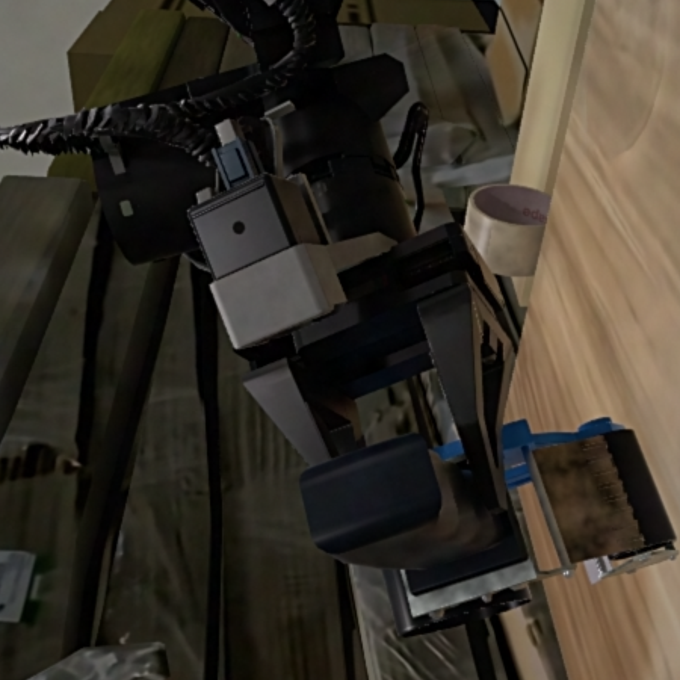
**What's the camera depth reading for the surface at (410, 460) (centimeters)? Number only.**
25.6

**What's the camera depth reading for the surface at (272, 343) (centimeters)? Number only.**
34.3

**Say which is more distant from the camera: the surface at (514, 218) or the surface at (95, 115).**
surface at (514, 218)

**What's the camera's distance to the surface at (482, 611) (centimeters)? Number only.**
45.0

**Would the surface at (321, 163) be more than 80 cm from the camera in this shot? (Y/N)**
N

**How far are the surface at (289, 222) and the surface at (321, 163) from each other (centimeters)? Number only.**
11.5

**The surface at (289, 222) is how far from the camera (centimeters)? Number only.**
25.0

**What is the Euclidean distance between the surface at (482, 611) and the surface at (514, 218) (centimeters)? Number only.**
42.2

